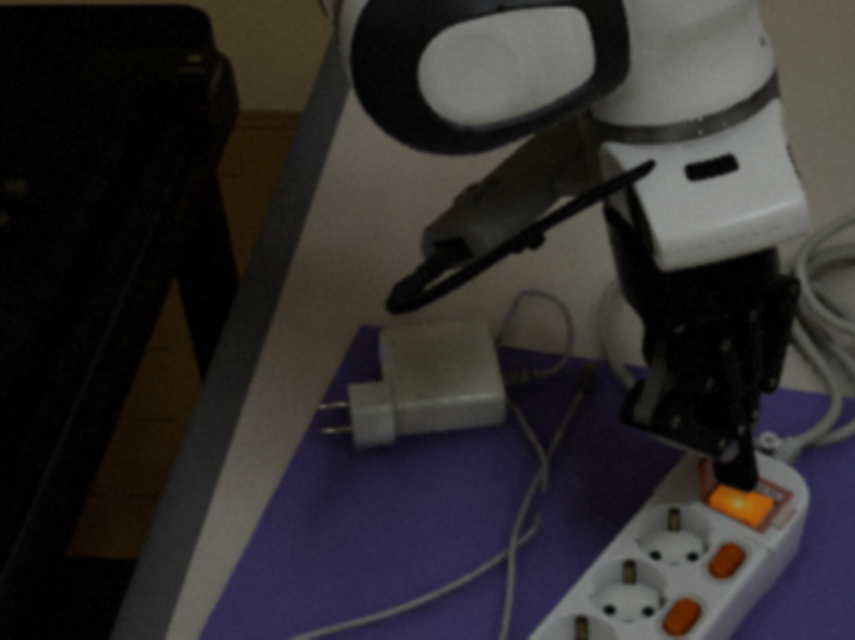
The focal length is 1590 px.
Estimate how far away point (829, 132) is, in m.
1.124
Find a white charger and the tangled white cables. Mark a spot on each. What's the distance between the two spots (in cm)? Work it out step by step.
White charger: pixel (465, 371), depth ≈ 91.9 cm
Tangled white cables: pixel (799, 264), depth ≈ 94.3 cm
Offset in the image plane ≈ 20.8 cm
Depth offset = 94.3 − 91.9 = 2.4 cm
Straight-line distance = √(offset in the image plane² + depth offset²) = √(20.8² + 2.4²) = 20.9 cm
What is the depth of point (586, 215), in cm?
107.1
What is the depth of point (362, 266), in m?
1.048
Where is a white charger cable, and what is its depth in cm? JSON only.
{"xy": [588, 369], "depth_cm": 94.3}
